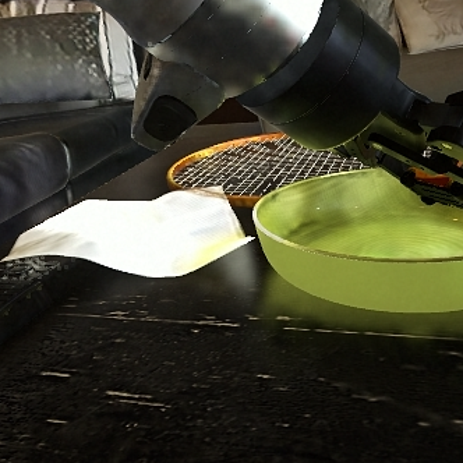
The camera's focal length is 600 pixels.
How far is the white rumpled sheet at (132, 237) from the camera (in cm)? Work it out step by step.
Real size ≈ 17.2 cm
Endpoints: (8, 254), (239, 224)
Size in pixels = √((239 − 8)² + (254 − 224)²) = 233 px
Depth = focal length × real size / size in pixels = 600 × 17.2 / 233 = 44.3 cm
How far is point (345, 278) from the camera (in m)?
0.30
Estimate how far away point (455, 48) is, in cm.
182.2
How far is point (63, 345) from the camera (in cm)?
31.4
